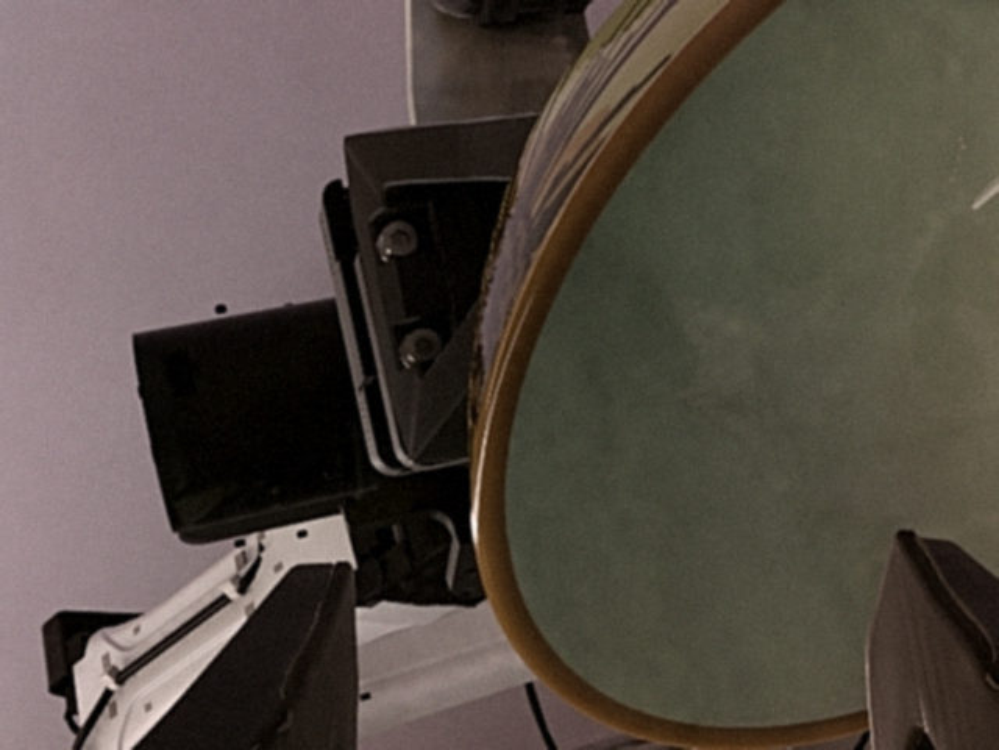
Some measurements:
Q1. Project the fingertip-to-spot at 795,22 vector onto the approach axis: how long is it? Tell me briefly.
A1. About 0.089 m along the axis.

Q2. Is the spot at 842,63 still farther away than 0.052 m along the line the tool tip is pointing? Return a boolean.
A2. true

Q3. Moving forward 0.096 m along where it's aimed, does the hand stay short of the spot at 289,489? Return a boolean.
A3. true

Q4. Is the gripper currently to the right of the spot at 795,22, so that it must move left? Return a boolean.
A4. false

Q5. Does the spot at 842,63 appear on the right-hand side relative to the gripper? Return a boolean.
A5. true

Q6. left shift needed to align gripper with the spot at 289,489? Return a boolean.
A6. true

